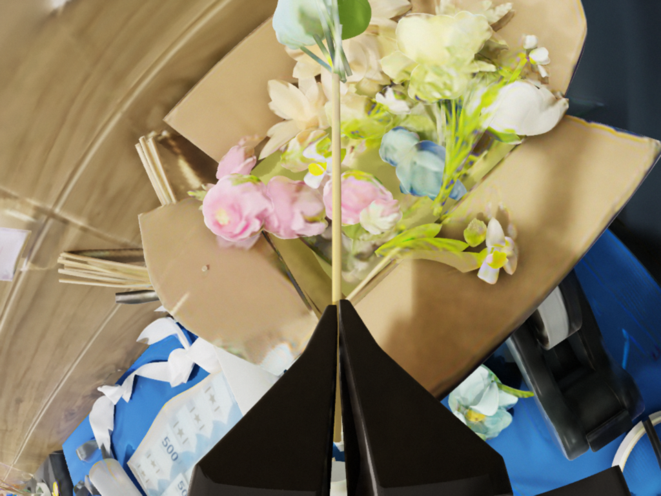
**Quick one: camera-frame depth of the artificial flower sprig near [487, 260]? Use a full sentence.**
In this image, the depth of the artificial flower sprig near [487, 260] is roughly 13.4 centimeters.

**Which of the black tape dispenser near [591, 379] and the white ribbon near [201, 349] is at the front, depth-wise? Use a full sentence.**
Between the white ribbon near [201, 349] and the black tape dispenser near [591, 379], the nearer to the camera turns out to be the black tape dispenser.

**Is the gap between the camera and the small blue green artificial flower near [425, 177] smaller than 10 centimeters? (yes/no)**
No.

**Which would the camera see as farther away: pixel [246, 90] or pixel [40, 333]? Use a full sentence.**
Between pixel [246, 90] and pixel [40, 333], the one lying at greater depth is pixel [40, 333].

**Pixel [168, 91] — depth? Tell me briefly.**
The z-distance from the camera to pixel [168, 91] is 21.8 centimeters.

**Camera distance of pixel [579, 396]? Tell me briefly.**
In camera coordinates, pixel [579, 396] has a depth of 16.1 centimeters.

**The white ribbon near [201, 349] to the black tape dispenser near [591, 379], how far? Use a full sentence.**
The real-world distance between the white ribbon near [201, 349] and the black tape dispenser near [591, 379] is approximately 33.3 centimeters.

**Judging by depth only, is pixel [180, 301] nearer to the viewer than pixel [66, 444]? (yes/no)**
Yes.

